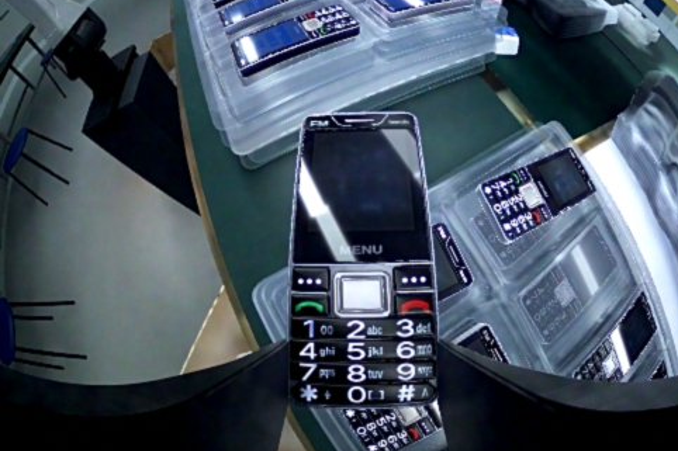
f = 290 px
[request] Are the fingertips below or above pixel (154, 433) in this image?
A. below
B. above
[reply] B
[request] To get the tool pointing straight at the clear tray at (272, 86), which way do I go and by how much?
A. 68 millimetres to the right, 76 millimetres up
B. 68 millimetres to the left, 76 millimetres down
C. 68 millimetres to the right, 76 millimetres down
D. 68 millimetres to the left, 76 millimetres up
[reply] D
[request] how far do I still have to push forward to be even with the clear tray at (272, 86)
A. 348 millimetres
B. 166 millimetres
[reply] B
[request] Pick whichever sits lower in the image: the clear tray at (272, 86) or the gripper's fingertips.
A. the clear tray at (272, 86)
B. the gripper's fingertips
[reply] B
